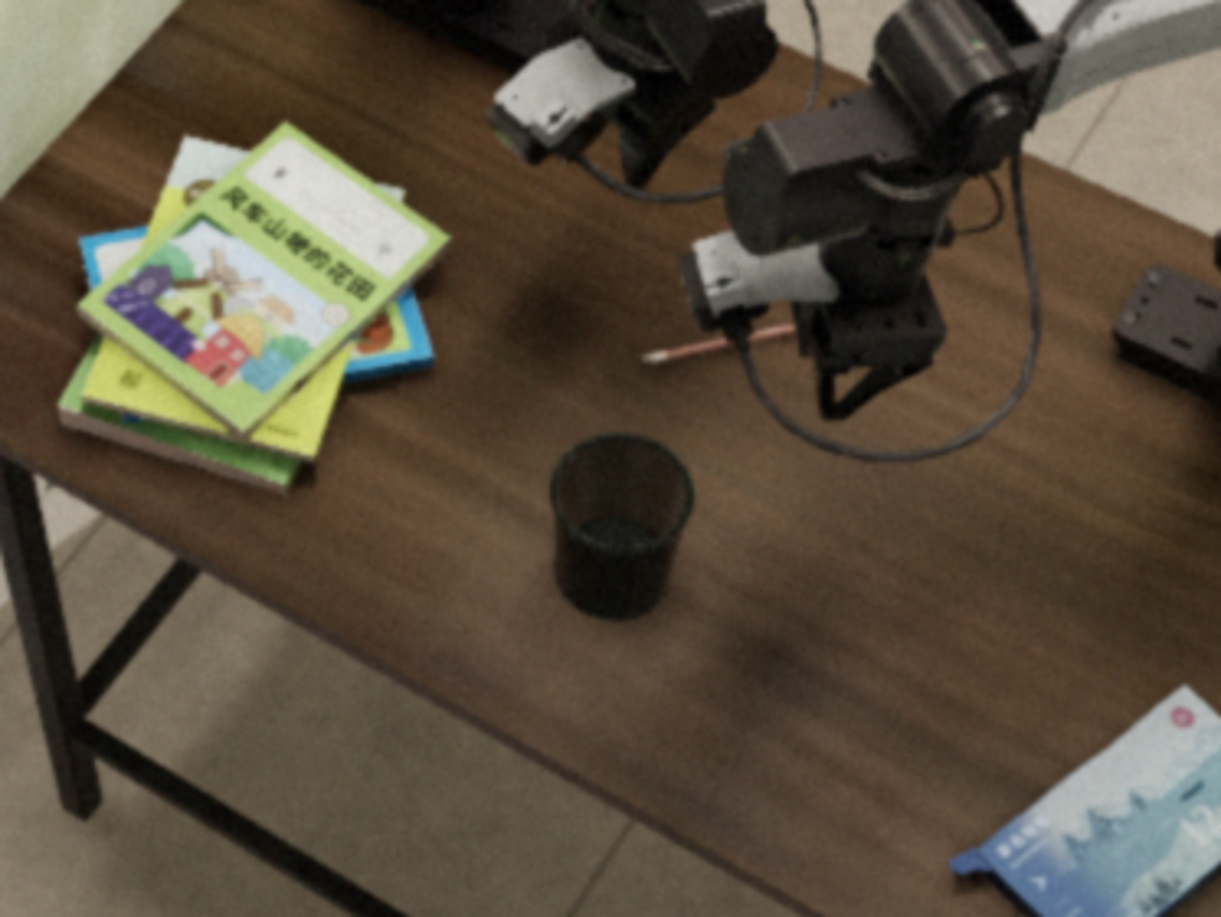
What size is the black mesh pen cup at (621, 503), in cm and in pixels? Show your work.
True size ~ 12.1 cm
Edge pixels: (621, 432), (621, 618)
Size in the image = 618 - 432 = 186 px
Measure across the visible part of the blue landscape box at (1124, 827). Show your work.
True size ~ 9.9 cm
Edge pixels: (1077, 769), (1184, 902)
Size in the image = sqrt((1184 - 1077)**2 + (902 - 769)**2) = 171 px
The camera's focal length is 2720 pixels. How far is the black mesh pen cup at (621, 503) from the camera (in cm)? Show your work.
Depth = focal length * true size / size in the image = 2720 * 12.1 / 186 = 176.9 cm
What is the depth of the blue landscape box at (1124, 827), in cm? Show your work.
Depth = focal length * true size / size in the image = 2720 * 9.9 / 171 = 157.5 cm
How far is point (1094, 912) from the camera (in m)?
1.608
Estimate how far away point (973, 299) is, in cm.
188.6
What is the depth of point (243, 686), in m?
2.582
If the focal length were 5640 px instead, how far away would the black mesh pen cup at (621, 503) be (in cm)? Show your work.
Depth = focal length * true size / size in the image = 5640 * 12.1 / 186 = 366.9 cm
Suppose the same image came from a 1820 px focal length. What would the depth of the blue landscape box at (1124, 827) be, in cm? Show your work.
Depth = focal length * true size / size in the image = 1820 * 9.9 / 171 = 105.4 cm
